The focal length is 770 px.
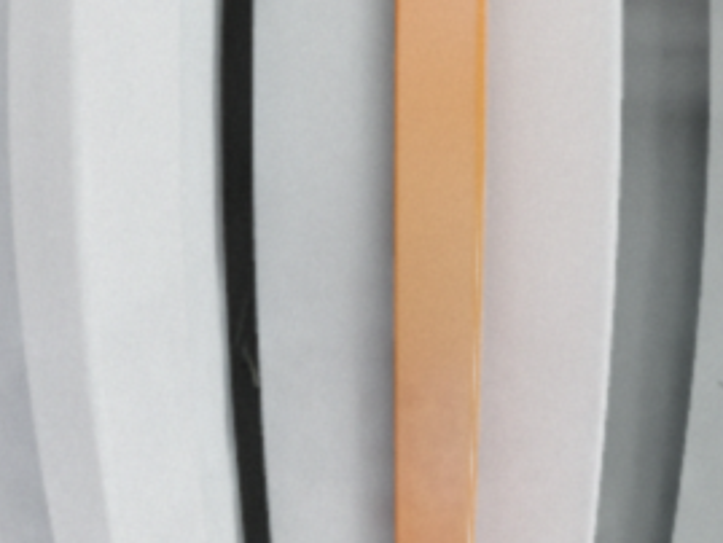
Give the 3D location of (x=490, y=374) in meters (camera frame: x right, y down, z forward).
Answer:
(0.036, 0.029, 0.214)

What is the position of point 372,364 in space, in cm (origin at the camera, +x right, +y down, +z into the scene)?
(0.3, 2.7, 22.1)

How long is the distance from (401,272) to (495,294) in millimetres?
36

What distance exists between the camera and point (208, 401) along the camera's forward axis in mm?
211

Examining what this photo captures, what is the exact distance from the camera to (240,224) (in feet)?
0.837

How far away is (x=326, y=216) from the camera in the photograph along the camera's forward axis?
0.714 ft

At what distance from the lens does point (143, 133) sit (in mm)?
183

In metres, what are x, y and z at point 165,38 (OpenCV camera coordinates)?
(-0.049, -0.059, 0.184)

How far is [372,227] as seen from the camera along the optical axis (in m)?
0.215

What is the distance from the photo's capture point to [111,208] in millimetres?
179

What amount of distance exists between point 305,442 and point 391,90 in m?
0.106

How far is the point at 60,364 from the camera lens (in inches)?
7.03

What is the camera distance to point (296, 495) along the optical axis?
23.3cm

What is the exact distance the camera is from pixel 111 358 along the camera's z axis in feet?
0.596

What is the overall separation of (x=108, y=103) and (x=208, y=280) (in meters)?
0.059

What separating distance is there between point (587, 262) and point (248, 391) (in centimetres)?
12.5
